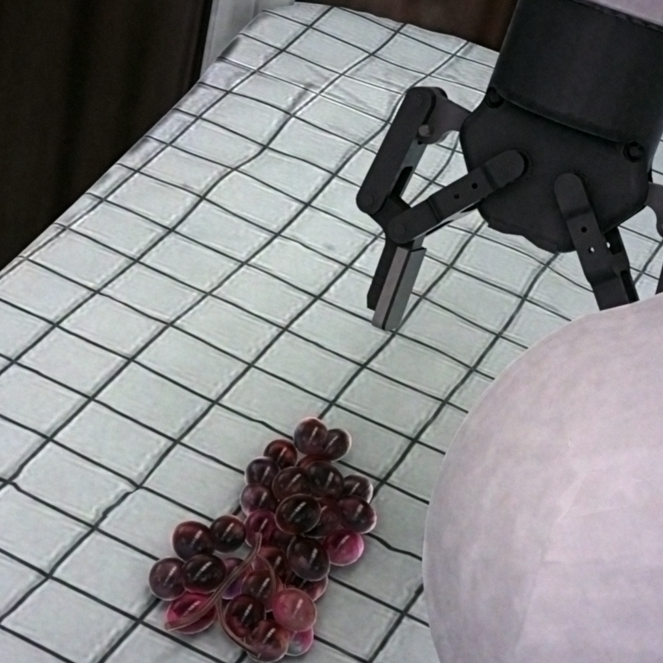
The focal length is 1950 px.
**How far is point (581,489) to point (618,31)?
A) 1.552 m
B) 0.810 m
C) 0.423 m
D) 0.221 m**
C) 0.423 m

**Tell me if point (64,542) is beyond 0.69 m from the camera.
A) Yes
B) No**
A) Yes

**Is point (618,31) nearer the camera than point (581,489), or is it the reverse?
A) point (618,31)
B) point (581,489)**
B) point (581,489)

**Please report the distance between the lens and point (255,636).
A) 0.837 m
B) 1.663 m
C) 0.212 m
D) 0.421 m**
A) 0.837 m

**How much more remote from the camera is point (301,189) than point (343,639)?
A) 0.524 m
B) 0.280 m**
B) 0.280 m

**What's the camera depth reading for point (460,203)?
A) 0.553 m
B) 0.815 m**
B) 0.815 m

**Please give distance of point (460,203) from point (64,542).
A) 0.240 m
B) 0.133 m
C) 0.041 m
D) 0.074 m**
A) 0.240 m

